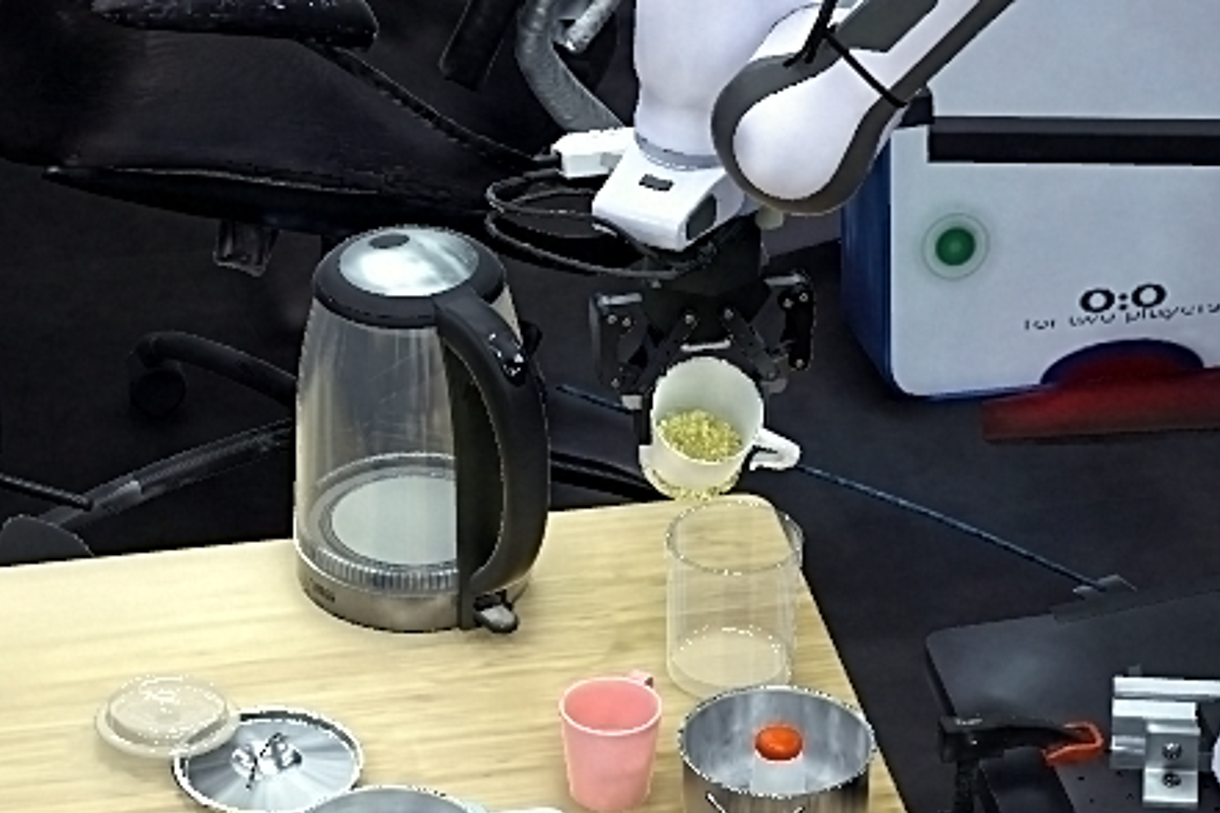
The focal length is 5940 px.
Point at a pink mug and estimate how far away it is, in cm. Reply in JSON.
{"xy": [615, 772], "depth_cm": 364.2}
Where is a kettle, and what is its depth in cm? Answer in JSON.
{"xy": [432, 496], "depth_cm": 377.9}
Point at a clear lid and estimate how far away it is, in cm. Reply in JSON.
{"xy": [128, 717], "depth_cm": 370.2}
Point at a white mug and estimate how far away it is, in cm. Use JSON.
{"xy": [698, 374], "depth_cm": 380.8}
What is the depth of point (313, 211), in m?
4.840
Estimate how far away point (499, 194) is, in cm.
487.6
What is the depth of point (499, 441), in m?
3.716
